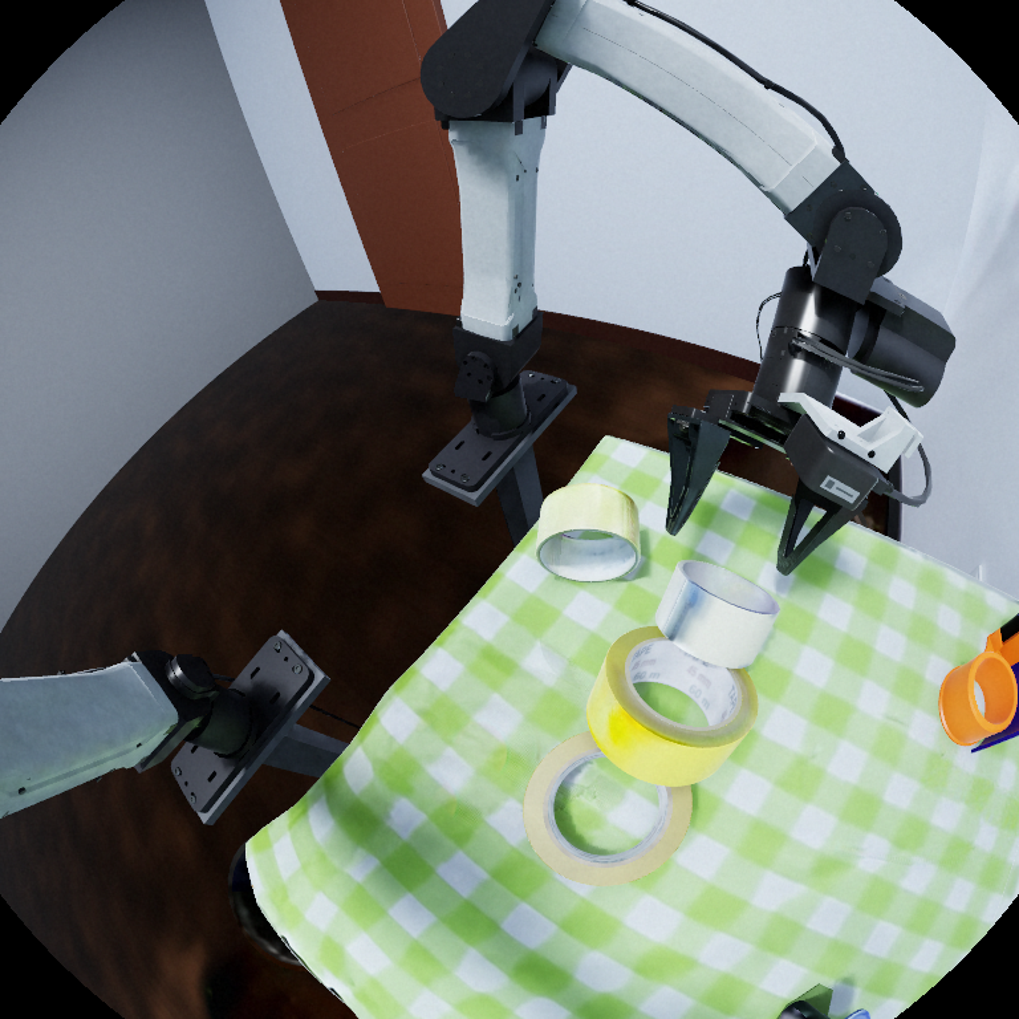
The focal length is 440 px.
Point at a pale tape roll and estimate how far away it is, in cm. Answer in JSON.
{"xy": [601, 516], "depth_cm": 31.5}
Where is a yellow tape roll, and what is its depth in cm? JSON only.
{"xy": [640, 754], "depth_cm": 21.6}
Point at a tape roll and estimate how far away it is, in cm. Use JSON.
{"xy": [718, 609], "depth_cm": 25.1}
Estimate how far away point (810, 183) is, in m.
0.150
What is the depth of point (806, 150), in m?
0.138
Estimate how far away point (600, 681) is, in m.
0.253
